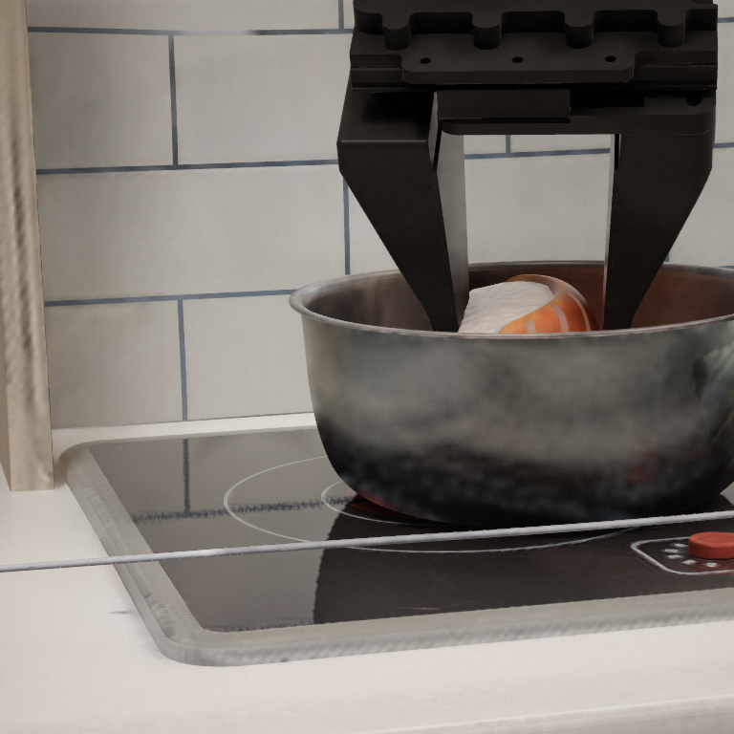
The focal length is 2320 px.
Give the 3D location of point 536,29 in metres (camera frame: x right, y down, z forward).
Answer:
(0.037, -0.074, 0.509)

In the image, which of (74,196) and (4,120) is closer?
(4,120)

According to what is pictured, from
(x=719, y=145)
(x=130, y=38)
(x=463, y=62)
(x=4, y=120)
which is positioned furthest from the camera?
(x=719, y=145)

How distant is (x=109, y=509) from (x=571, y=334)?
0.411 ft

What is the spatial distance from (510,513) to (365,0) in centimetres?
11.8

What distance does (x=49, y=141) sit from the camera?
0.649m

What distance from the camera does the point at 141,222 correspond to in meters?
0.660

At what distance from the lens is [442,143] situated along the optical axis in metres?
0.529

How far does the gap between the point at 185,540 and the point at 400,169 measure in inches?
3.78

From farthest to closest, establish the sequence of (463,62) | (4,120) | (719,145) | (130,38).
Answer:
(719,145), (130,38), (4,120), (463,62)

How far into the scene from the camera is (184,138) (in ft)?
2.161

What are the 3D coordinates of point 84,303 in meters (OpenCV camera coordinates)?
(-0.080, -0.018, 0.659)

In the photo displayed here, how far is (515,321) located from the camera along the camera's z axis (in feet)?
1.756

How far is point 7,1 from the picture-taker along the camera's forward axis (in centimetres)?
56.7

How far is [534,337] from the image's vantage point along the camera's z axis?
493mm

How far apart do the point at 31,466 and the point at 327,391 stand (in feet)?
0.316

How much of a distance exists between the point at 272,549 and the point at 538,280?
0.651 feet

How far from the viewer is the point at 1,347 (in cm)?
58.9

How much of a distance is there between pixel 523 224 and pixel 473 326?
0.152 meters

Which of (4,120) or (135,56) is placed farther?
(135,56)

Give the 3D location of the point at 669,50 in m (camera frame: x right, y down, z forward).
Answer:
(0.065, -0.068, 0.500)

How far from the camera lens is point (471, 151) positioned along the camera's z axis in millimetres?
681

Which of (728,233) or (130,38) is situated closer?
(130,38)
